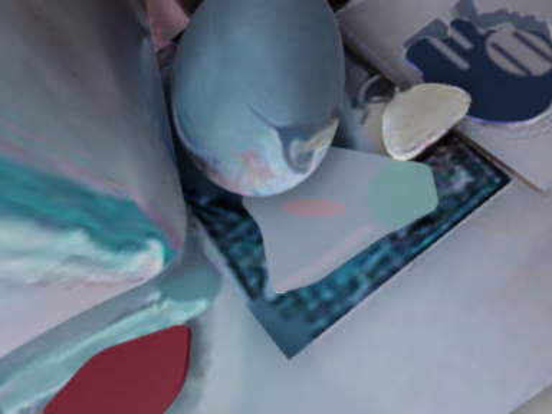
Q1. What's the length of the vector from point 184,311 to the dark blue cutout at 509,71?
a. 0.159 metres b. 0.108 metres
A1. b. 0.108 metres

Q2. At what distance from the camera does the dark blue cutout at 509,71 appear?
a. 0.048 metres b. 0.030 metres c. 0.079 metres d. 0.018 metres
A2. c. 0.079 metres

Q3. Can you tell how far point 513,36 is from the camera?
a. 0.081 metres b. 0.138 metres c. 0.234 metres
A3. a. 0.081 metres

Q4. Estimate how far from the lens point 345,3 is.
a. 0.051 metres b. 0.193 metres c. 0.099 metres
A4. c. 0.099 metres

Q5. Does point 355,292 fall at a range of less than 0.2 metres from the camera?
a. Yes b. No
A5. a. Yes

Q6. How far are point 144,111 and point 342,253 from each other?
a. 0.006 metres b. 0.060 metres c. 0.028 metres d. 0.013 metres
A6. b. 0.060 metres

